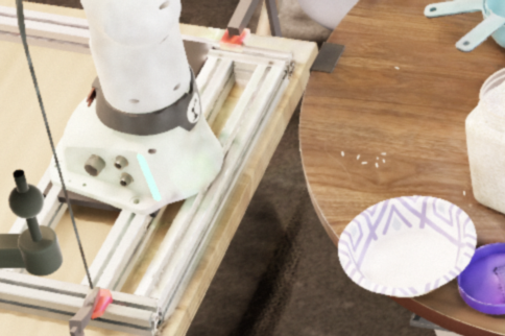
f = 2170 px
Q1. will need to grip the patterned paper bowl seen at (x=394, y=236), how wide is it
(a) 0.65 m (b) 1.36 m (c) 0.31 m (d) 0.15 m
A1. (d)

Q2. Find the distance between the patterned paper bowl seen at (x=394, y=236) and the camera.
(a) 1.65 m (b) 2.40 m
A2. (b)

